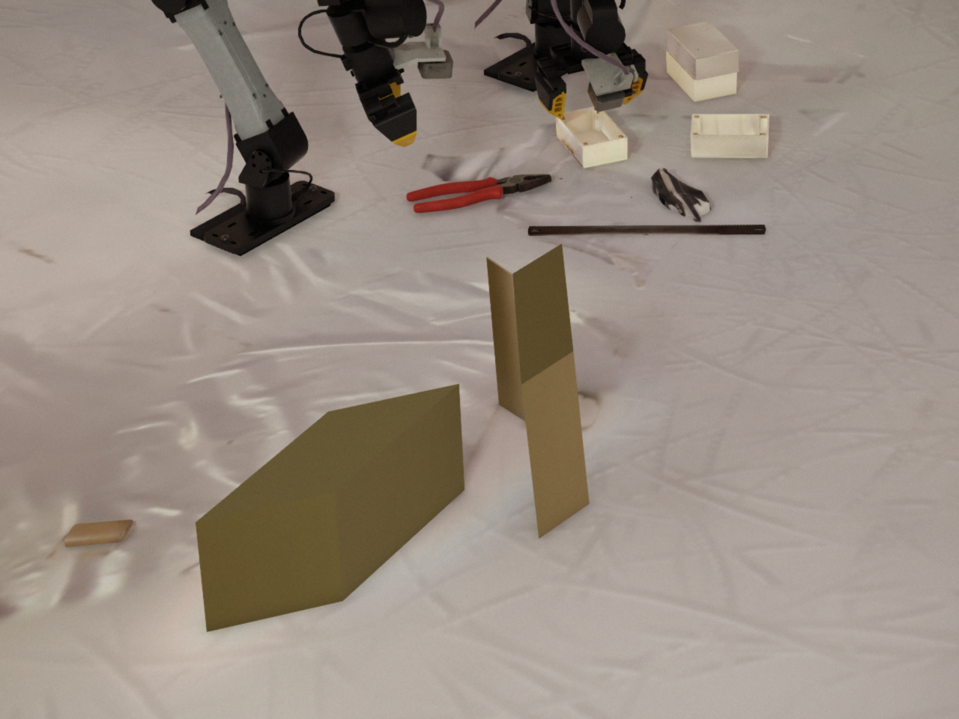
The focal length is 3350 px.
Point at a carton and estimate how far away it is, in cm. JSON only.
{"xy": [342, 495], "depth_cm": 378.9}
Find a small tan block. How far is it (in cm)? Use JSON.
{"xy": [112, 532], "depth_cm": 397.3}
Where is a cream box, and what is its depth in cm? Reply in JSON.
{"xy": [713, 134], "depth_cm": 480.6}
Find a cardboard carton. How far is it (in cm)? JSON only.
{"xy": [521, 346], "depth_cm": 391.4}
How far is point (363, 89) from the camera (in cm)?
440.1
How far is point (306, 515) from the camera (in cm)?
377.6
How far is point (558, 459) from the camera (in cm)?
393.2
